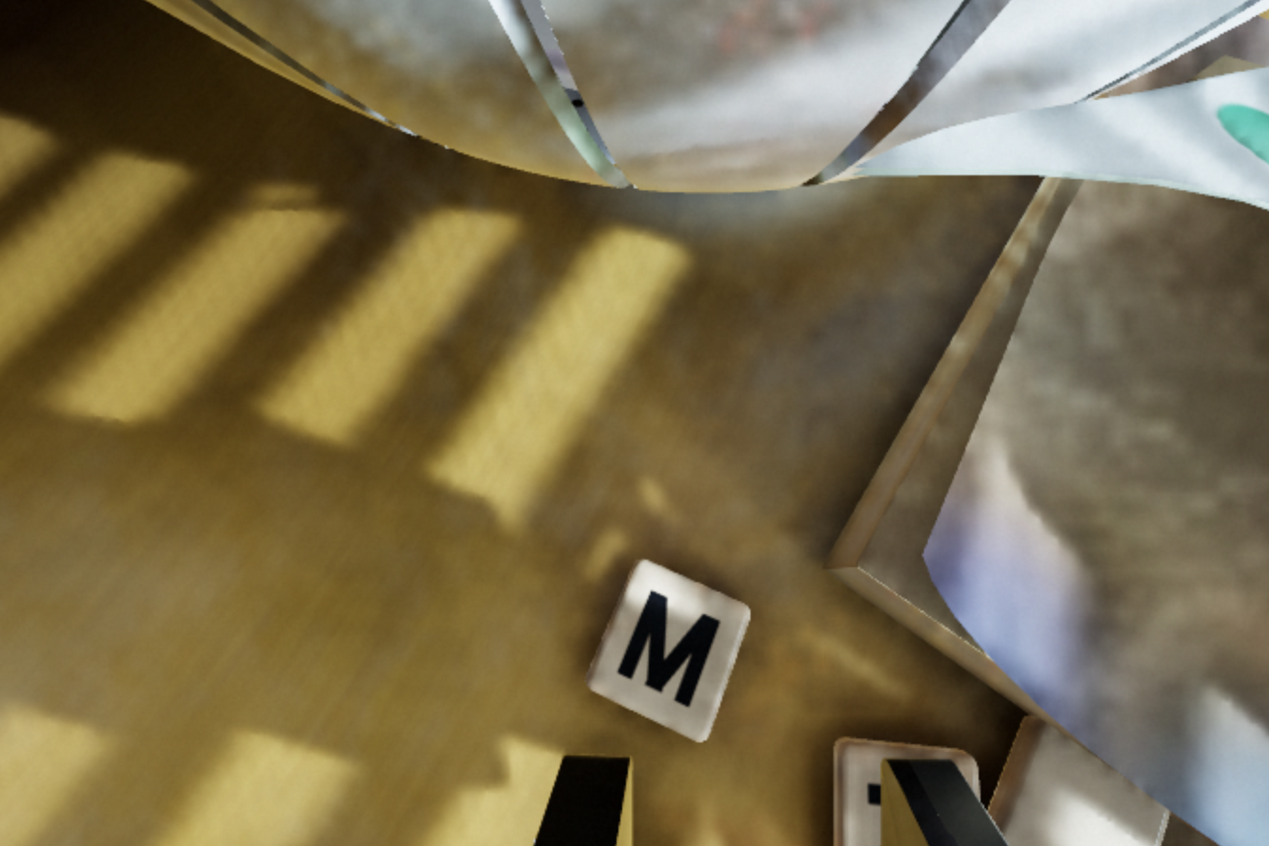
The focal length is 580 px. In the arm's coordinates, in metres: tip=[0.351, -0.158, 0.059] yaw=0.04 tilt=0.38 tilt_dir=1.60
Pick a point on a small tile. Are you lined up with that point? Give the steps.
Small tile: pixel (685, 645)
Where the gripper would land: (740, 785)
Gap right in the image: about -0.007 m
Gap up in the image: about 0.017 m
Image right, in the arm's axes = (cos(yaw), sin(yaw)) = (cos(0.04), sin(0.04)) = (0.999, 0.040)
Image up, in the arm's axes = (-sin(yaw), cos(yaw)) = (-0.040, 0.999)
Move = gap right * image right + gap up * image up = -0.007 * (0.999, 0.040) + 0.017 * (-0.040, 0.999) = (-0.008, 0.017) m
New position = tip + move = (0.351, -0.158) + (-0.008, 0.017) = (0.343, -0.141) m
Length of the move = sqrt((-0.008)^2 + 0.017^2) = 0.019 m
Lined up (within 0.02 m)? 0.019 < 0.02, so yes
